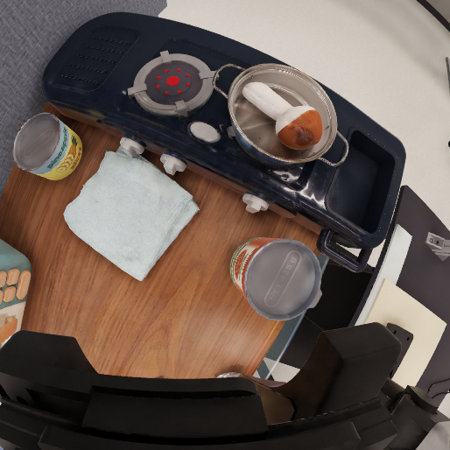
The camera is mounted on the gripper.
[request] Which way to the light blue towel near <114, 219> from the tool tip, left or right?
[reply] Left.
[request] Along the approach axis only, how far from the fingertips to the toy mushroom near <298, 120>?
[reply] 7.7 centimetres along the approach axis.
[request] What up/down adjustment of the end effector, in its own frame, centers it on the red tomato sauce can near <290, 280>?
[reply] It's 4.3 centimetres up.
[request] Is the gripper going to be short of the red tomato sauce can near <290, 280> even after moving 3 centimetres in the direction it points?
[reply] Yes.
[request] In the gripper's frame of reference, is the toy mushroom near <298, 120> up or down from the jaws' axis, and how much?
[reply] It's 17.1 centimetres up.
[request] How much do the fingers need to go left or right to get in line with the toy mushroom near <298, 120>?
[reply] It comes to 7.8 centimetres right.
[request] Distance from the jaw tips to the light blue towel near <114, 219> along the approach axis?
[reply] 12.8 centimetres more.
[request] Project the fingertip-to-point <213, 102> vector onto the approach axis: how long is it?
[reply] Point <213, 102> is 13.7 centimetres ahead.
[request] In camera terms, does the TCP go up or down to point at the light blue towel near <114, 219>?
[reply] Should be up.
